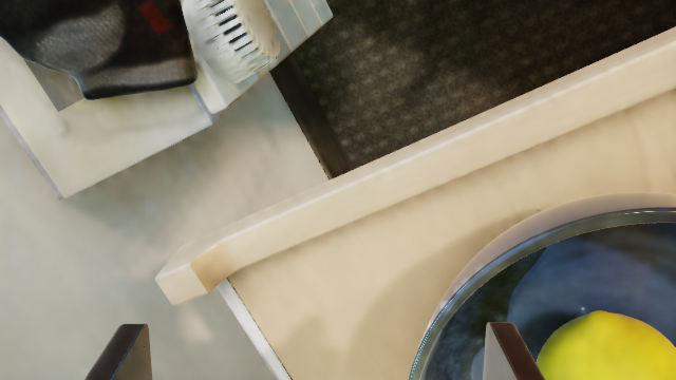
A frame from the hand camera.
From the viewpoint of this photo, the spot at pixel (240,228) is 32.4 cm away.
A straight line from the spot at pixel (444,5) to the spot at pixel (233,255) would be 71.4 cm long.
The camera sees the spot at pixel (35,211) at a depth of 42.0 cm.
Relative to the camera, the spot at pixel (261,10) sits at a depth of 42.4 cm.
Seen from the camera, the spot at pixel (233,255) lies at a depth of 32.6 cm.
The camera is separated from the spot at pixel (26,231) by 40.8 cm.
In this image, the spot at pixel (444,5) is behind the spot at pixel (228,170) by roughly 25.7 cm.
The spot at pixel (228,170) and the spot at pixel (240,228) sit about 36.8 cm from each other.
